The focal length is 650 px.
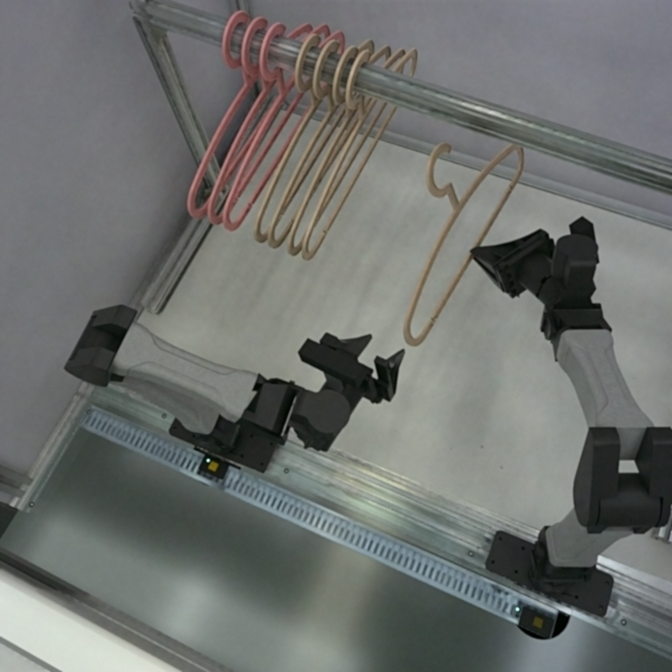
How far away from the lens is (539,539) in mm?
1004

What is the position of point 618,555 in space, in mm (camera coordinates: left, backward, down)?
(-474, -1090, 368)

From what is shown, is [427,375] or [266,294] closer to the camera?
[427,375]

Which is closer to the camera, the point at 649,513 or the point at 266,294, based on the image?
the point at 649,513

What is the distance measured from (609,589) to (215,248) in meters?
0.979

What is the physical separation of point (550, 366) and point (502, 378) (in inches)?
3.77

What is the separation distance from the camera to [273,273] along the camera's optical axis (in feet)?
4.436

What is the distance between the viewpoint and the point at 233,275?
4.447ft

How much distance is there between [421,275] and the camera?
3.248 feet

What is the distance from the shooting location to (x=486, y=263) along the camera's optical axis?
1036 mm

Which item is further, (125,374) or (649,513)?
(125,374)

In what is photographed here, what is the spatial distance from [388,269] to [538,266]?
0.409 metres

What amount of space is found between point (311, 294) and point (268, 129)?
443 millimetres

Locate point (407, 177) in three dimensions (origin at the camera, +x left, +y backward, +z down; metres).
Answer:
(-0.158, -1.434, -0.351)

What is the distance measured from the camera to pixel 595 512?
28.85 inches

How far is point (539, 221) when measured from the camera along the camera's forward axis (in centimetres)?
136.8

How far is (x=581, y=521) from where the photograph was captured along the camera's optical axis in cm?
76.1
